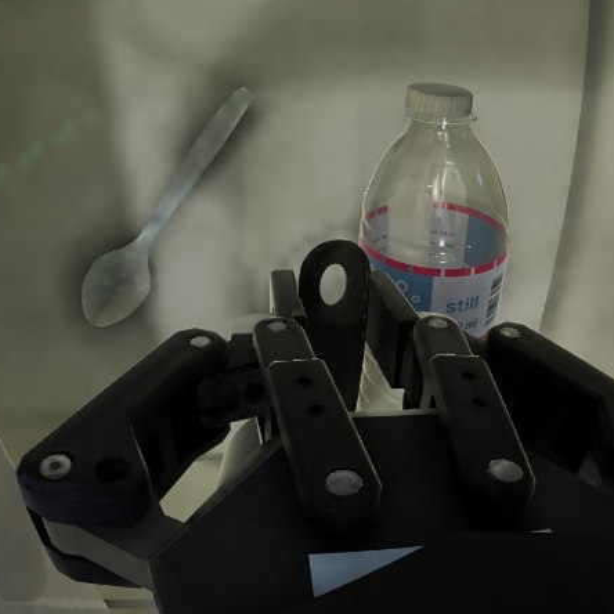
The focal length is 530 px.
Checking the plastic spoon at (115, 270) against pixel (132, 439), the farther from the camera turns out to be the plastic spoon at (115, 270).
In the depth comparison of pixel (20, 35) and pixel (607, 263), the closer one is pixel (20, 35).
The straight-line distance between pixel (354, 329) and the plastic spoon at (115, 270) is 12.2 centimetres.
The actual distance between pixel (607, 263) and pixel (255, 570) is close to 23.6 centimetres.
